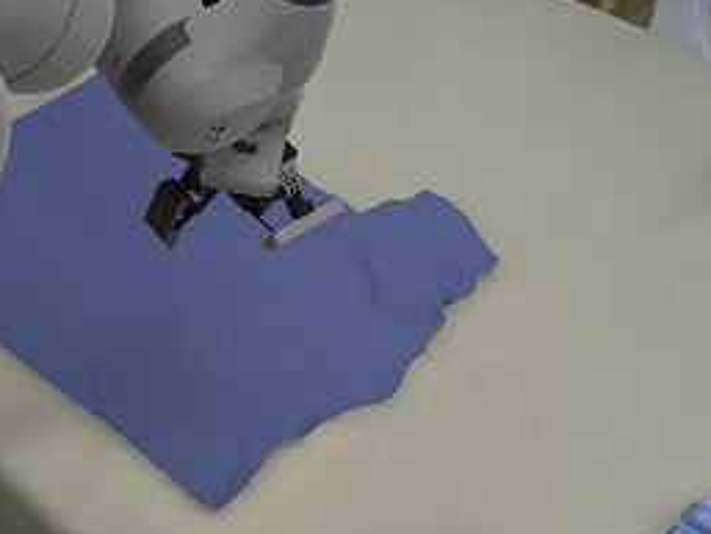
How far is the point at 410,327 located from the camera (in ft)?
4.45

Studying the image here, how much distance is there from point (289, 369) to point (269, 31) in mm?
496

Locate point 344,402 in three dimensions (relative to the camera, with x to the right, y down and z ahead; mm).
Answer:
(-12, 146, 1272)

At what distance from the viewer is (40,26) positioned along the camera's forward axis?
0.63 m

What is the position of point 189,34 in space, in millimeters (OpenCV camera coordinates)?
(-122, -169, 878)

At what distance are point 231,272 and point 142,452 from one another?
276 mm

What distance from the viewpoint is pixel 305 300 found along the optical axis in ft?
4.50

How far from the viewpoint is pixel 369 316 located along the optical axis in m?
1.36

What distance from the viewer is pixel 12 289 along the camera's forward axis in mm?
1357

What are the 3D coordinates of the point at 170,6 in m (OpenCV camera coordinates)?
(-0.137, -0.191, 0.887)

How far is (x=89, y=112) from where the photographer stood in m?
1.59

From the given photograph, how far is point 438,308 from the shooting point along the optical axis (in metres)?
1.37

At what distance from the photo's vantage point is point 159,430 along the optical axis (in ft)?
4.02

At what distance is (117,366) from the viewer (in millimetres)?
1288

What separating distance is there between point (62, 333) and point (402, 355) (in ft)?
1.26
